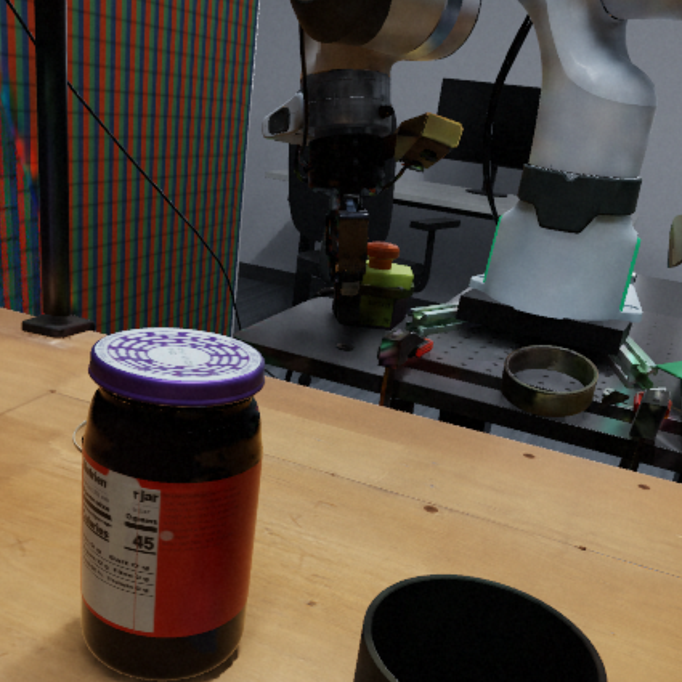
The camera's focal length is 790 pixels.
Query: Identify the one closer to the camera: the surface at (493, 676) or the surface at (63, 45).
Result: the surface at (493, 676)
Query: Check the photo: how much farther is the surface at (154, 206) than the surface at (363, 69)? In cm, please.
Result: 72.0 cm
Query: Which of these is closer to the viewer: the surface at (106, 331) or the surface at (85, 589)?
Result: the surface at (85, 589)
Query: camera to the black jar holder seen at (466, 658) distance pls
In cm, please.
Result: 30.2 cm
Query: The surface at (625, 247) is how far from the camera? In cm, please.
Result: 83.7 cm
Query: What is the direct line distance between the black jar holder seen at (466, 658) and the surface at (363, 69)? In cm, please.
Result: 59.2 cm
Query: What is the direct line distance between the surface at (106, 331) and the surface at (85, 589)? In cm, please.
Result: 116.4 cm
